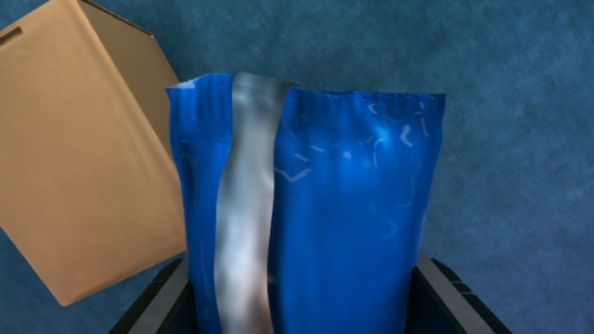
The estimated depth of the blue packet near <280, 256> from the camera is six centimetres.
Pixel <500, 167> appears at a camera distance of seventeen centimetres.
Between pixel <367, 60> and pixel <217, 96>, the distance is thirteen centimetres.
Seen from the camera, pixel <351, 11> lies at a depth of sixteen centimetres.
A straight line from the blue packet near <280, 256> to pixel <351, 11> would be fifteen centimetres long.
The 3D distance between pixel <136, 115> and pixel <457, 239> comes to twenty-one centimetres.
